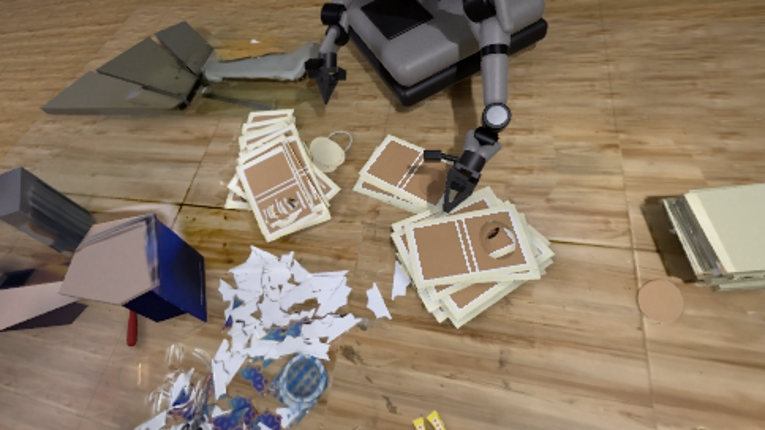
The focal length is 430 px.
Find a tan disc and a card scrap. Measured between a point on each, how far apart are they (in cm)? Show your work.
Tan disc: at (664, 299), depth ≈ 87.3 cm
Card scrap: at (277, 318), depth ≈ 107.2 cm
Offset in the image plane ≈ 81.6 cm
Depth offset = 107.2 - 87.3 = 19.9 cm
Straight-line distance = sqrt(offset in the image plane^2 + depth offset^2) = sqrt(81.6^2 + 19.9^2) = 84.0 cm
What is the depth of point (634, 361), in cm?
83.1
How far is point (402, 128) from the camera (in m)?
1.304
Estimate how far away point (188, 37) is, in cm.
182.9
